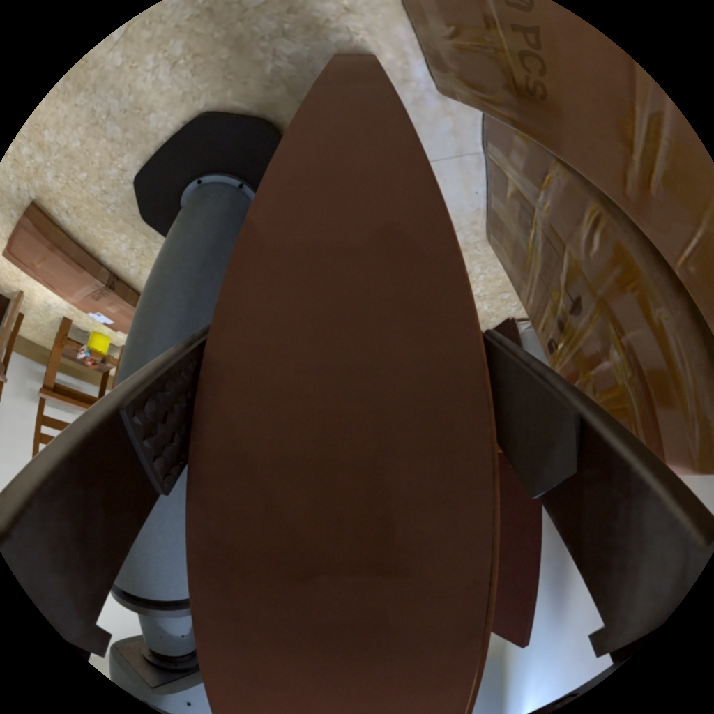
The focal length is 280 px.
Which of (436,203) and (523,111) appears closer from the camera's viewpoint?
(436,203)

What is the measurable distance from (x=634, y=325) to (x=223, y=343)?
0.393 metres

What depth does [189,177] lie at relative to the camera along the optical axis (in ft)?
1.488

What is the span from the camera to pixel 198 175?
17.89 inches

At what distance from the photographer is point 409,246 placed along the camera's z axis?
83 millimetres

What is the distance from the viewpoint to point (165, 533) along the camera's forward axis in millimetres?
261

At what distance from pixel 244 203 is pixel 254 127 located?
172 mm

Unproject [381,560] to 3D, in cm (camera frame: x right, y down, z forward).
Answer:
(0.5, 4.5, 5.0)

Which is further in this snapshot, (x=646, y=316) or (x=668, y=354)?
(x=646, y=316)

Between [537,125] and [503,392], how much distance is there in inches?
13.30

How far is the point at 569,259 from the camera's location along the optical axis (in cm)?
32.1

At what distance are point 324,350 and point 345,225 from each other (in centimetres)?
4.5

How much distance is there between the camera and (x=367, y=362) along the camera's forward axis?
68 mm

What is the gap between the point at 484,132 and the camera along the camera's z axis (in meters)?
0.388

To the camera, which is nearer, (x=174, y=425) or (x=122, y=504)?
(x=122, y=504)

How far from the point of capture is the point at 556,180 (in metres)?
0.273

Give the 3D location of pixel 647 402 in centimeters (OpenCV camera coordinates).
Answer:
(35.0, 5.5, 20.4)
